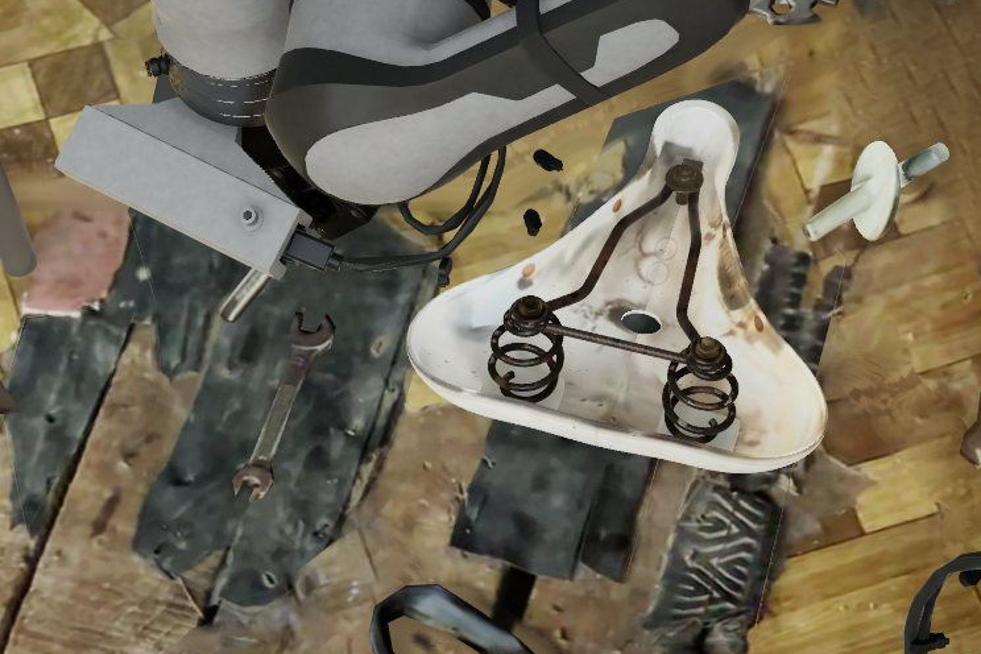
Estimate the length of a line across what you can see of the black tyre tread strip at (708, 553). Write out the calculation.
Real span: about 5.3 cm
Opposite edges: (672, 545), (768, 568)
Span in pixels = sqrt((768 - 672)^2 + (568 - 545)^2) = 99 px
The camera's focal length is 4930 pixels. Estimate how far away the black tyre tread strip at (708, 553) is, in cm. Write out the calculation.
Distance from the camera = focal length * real span / span in pixels = 4930 * 5.3 / 99 = 263.9 cm
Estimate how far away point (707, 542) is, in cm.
265.2
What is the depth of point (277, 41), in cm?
244.7
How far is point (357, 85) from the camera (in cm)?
232.9
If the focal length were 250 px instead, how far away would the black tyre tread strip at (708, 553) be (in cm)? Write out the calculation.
Distance from the camera = focal length * real span / span in pixels = 250 * 5.3 / 99 = 13.4 cm
